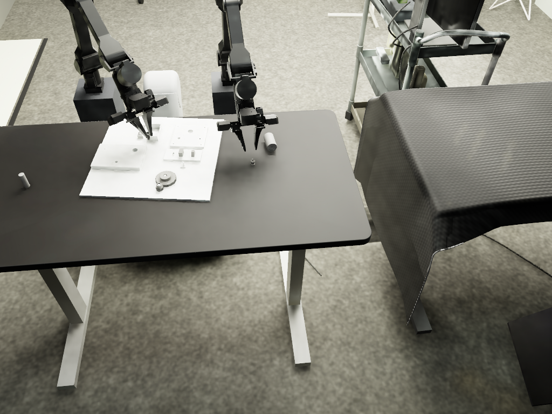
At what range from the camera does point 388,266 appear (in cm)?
221.6

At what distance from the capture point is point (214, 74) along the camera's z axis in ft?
6.083

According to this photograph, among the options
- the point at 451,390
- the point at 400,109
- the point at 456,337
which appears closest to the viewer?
the point at 400,109

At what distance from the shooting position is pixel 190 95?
310.2 centimetres

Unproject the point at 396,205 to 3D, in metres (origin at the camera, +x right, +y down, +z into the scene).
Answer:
(0.428, -0.007, 1.698)

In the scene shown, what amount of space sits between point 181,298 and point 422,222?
43.79 inches

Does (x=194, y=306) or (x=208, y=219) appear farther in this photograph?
(x=194, y=306)

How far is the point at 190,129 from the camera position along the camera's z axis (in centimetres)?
159.7

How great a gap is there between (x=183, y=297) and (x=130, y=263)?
0.322 m

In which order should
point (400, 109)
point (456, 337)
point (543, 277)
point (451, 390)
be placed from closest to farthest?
point (400, 109) → point (451, 390) → point (456, 337) → point (543, 277)

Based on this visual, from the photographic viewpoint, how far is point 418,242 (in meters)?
1.541

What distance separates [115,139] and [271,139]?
51.3cm

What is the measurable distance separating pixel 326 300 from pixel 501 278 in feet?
2.670

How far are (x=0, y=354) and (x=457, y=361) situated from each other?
5.965 feet

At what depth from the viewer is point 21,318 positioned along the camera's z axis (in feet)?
6.583

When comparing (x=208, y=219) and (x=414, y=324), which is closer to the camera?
(x=208, y=219)

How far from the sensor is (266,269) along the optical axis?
7.188ft

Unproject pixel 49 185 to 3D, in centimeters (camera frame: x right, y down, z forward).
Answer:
(-68.0, -6.4, 143.2)

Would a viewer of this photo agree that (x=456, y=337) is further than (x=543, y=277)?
No

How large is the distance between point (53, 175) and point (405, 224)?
1.148 meters

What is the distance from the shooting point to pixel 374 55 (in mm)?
2614

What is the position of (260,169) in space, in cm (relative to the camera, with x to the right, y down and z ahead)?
(-4.8, -11.7, 149.3)

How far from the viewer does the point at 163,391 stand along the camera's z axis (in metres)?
1.809
